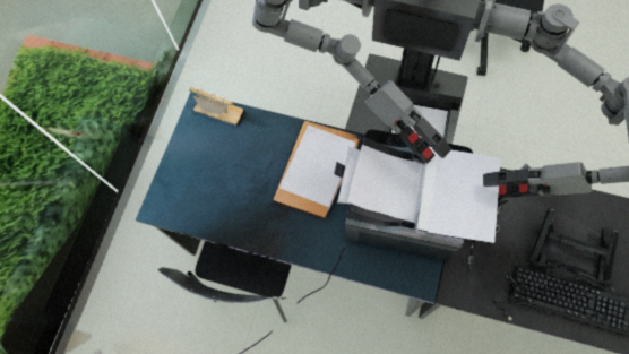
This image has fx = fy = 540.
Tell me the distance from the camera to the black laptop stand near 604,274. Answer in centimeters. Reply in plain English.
The distance between the lens and the black laptop stand near 604,274 is 196cm.
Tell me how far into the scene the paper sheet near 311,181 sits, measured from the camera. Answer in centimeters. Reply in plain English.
Relative to the camera, the paper sheet near 311,181 sits at a depth of 217cm.
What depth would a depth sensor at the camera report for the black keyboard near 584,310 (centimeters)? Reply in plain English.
Measured from the camera, the black keyboard near 584,310 is 194cm away.
